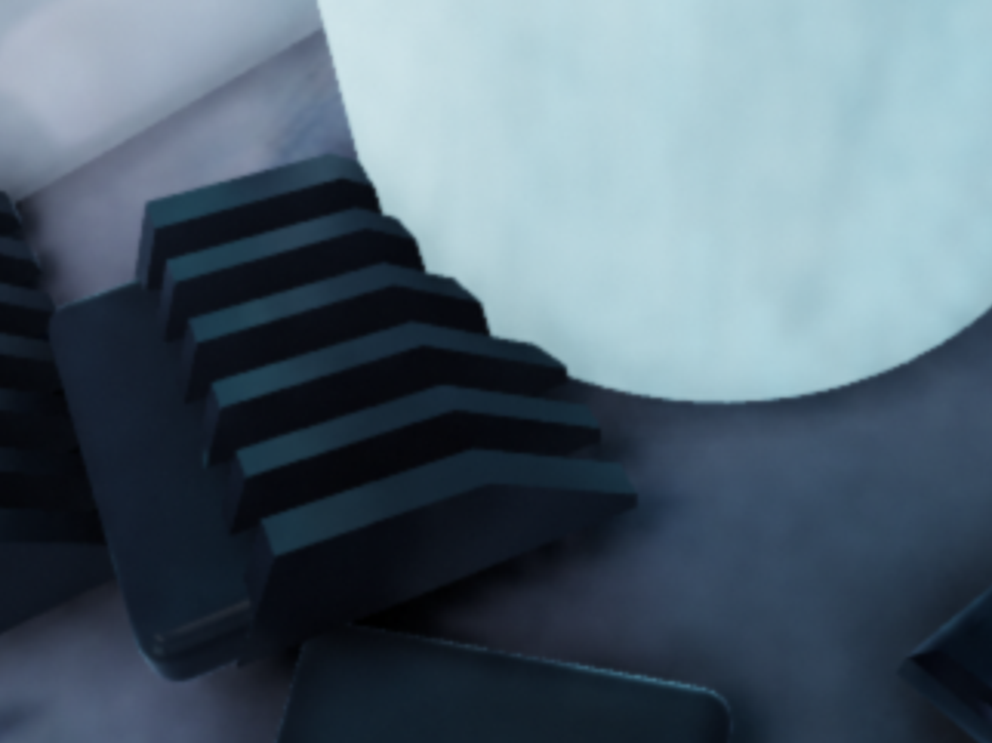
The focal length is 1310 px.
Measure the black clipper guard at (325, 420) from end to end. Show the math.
Actual size ~ 3.9 cm
Edge pixels: (228, 179), (400, 603)
Size in pixels = sqrt((400 - 228)**2 + (603 - 179)**2) = 458 px
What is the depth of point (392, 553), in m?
0.097
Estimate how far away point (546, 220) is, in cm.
9.4
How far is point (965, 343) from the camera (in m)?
0.116
